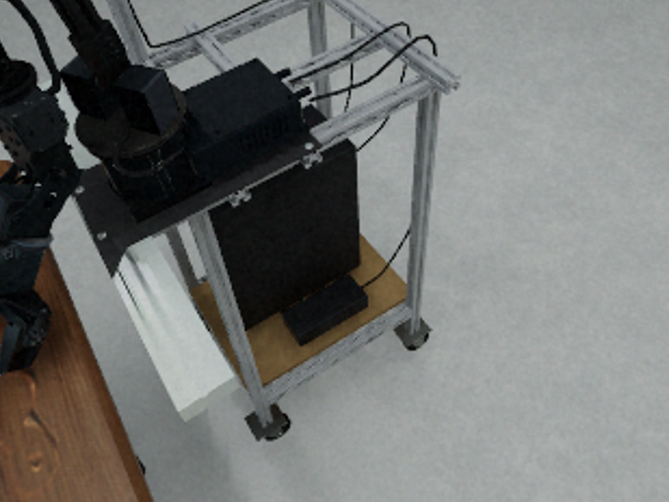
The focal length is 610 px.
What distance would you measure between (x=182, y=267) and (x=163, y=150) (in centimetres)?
56.2

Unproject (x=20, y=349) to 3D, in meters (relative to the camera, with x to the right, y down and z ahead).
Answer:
(-0.246, 0.075, 0.475)

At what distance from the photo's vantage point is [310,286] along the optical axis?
107.4 centimetres

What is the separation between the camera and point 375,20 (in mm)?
743

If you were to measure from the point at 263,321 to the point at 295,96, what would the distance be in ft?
1.860

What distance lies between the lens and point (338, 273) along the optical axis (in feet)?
3.604

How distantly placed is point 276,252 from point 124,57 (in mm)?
497

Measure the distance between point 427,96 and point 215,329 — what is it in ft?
1.875

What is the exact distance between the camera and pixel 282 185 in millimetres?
851

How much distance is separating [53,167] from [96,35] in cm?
10.7

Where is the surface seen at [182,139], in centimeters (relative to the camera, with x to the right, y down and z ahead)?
(-14.1, -10.4, 54.8)

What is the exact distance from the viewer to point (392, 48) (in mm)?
722

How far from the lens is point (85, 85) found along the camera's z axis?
1.620ft

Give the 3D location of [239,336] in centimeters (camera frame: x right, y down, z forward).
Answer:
(-13.1, 11.2, 83.4)

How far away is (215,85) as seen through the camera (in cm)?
59.5

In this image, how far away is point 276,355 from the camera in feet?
3.366

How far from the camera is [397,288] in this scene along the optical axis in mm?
1093
